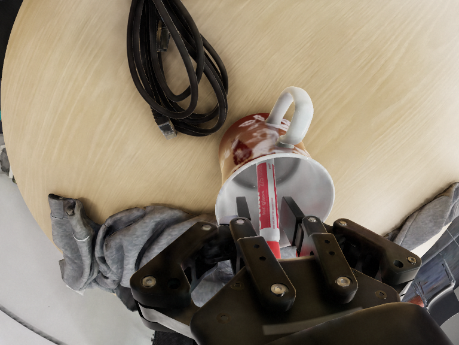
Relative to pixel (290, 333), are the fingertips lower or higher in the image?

The fingertips are higher in the image.

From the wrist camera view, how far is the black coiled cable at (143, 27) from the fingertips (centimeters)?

I estimate 18.4 centimeters.

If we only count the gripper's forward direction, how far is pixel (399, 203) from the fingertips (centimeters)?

Approx. 9.9 centimeters.

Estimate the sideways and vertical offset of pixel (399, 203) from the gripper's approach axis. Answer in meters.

To line the gripper up with pixel (399, 203) in its own frame, it should move 0.257 meters to the right and 0.057 meters down.

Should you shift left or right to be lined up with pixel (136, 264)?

Confirmed: left.

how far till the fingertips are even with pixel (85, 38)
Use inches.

Roughly 1.9 inches ahead of the tips.

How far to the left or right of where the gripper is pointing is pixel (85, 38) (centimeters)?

Approximately 17.1 centimeters to the left.

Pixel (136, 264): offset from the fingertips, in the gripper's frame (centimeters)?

Move the gripper 15.0 centimeters to the left, 12.2 centimeters down and 7.0 centimeters forward.

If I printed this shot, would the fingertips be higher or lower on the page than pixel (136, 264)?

The fingertips are higher in the shot.

